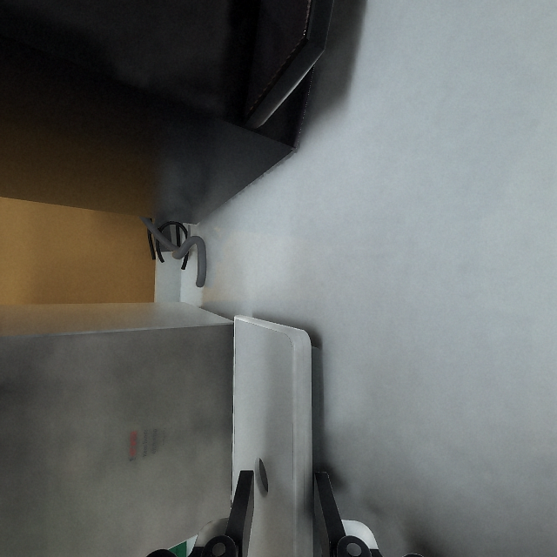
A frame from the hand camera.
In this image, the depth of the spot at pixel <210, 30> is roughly 13 cm.
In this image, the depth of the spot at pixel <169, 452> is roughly 19 cm.
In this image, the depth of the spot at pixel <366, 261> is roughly 12 cm.
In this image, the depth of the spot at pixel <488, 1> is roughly 8 cm.
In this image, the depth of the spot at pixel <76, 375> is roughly 16 cm.
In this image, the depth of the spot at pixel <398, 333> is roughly 11 cm.
